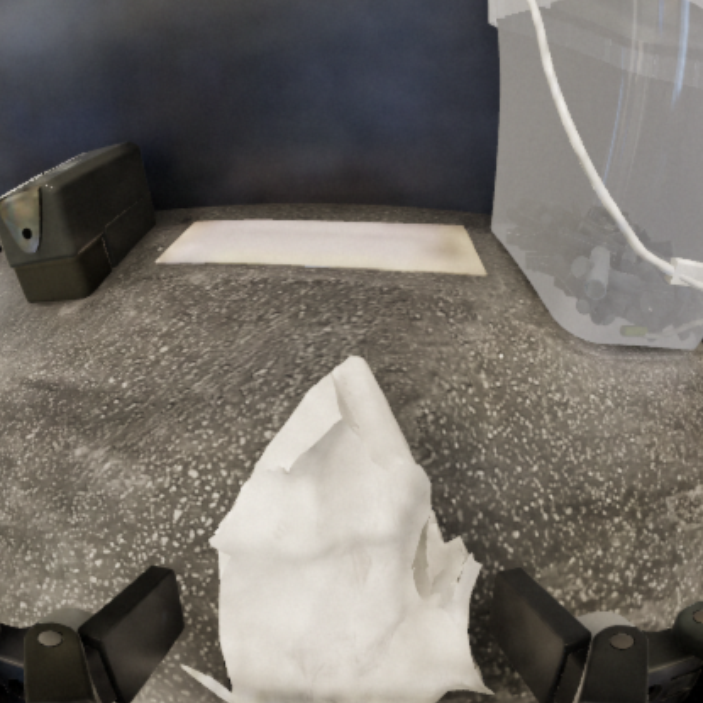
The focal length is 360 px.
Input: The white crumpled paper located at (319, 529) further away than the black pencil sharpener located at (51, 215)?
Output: no
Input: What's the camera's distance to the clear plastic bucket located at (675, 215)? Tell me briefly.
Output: 4.8 inches from the camera.
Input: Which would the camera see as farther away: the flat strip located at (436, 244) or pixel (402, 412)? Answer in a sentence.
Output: The flat strip located at (436, 244) is deeper.
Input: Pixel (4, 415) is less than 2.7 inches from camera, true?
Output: no
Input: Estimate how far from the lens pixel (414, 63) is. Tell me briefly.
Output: Looks like 10.4 inches.
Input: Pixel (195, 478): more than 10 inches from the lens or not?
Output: no
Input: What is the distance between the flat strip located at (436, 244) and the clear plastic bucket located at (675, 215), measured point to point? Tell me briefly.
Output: Estimated: 7.6 inches.
